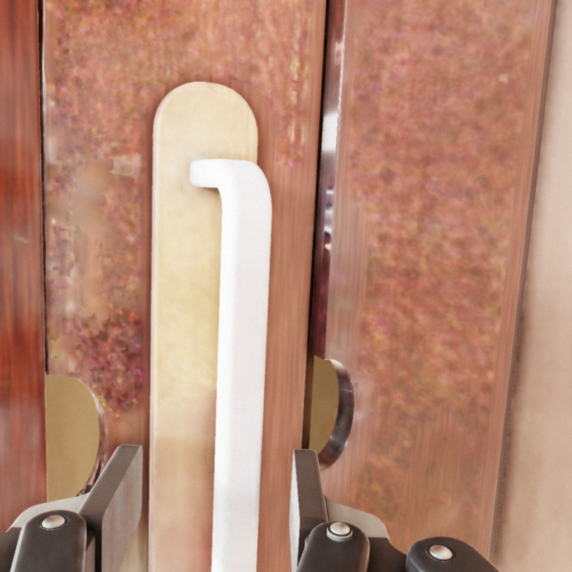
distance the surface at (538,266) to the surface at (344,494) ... 122 mm
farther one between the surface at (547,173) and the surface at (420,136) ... The surface at (547,173)
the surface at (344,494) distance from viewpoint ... 204 mm
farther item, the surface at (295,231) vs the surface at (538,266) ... The surface at (538,266)
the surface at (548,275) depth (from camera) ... 236 mm
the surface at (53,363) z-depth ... 155 mm
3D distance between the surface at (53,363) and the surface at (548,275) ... 189 mm
